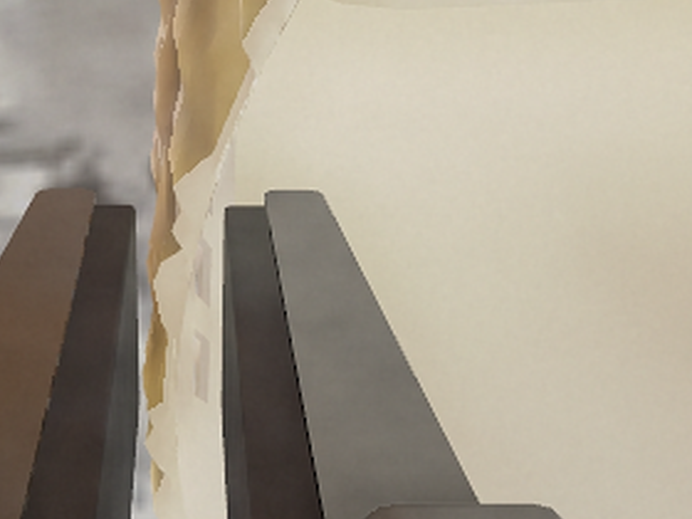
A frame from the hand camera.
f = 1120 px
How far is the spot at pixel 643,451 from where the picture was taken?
10.0 centimetres
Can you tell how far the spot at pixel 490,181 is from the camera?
10.7 centimetres
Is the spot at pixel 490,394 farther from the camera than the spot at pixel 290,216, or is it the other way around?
the spot at pixel 490,394
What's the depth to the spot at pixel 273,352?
6.1 centimetres
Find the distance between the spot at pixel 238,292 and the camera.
6.8 centimetres
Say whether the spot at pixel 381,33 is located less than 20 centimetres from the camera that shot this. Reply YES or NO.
YES
